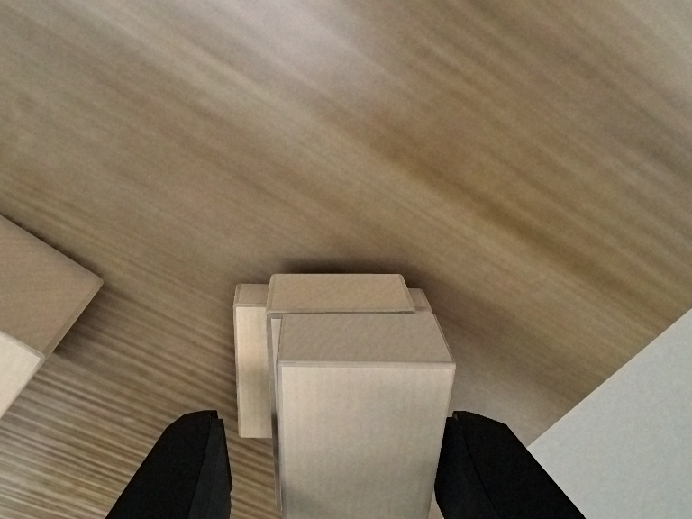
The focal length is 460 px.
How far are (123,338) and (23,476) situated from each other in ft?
0.221

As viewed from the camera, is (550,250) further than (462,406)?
No

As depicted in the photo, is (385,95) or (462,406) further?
(462,406)

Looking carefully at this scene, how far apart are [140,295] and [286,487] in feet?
0.191

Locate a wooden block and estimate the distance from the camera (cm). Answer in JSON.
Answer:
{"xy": [363, 444], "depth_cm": 8.2}

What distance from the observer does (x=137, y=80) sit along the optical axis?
3.50 inches

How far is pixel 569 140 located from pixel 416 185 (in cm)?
3.3

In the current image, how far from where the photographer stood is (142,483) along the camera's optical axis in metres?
0.075

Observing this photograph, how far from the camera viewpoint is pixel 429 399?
78 mm

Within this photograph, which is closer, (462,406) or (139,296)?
(139,296)

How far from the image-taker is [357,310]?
89 mm

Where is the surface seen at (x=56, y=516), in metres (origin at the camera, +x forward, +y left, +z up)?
(0.147, 0.097, -0.086)

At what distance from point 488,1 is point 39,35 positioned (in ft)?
0.280

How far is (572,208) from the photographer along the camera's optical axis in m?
0.110

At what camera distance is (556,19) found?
9.1 cm

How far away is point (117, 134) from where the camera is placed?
93mm

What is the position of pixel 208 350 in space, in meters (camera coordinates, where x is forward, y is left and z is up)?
(0.120, 0.037, -0.024)

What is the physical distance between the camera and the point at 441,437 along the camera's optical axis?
82mm
